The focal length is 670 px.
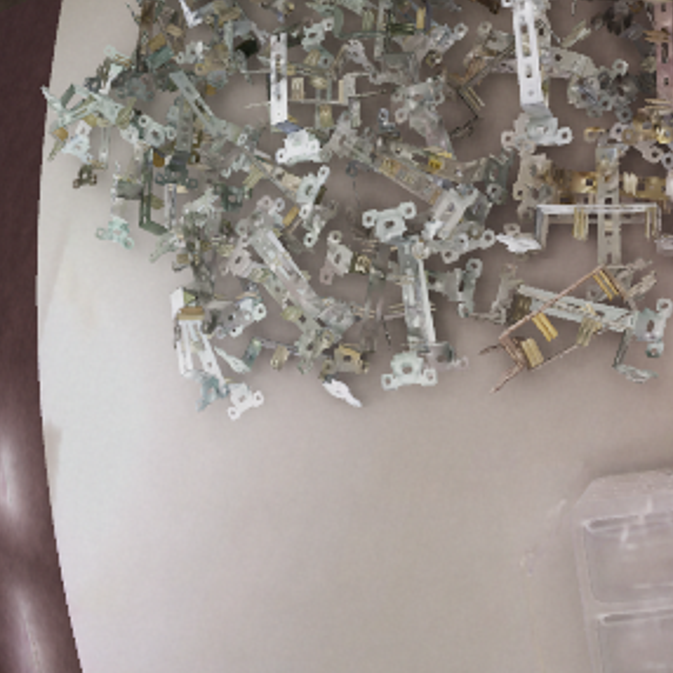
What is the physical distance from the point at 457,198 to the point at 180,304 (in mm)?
219

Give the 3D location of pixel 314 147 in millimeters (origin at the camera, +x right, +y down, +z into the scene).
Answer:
(-16, -123, 431)

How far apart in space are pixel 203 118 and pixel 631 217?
0.300 m

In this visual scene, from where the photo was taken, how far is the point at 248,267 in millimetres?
457

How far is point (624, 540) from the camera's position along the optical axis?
302mm

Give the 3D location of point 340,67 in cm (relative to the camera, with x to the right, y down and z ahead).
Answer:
(-0.1, -17.9, 42.7)

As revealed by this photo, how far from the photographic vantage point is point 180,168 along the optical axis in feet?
1.589

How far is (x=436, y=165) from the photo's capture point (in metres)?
0.372

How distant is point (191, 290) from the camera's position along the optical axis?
48.8 cm

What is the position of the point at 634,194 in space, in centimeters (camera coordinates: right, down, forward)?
(15.8, -7.3, 32.9)

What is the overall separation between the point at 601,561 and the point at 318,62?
0.371 meters

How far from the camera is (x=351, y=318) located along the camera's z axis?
0.436 m

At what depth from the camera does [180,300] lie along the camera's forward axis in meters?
0.477

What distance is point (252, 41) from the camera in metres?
0.473

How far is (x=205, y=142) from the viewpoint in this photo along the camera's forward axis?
495 mm
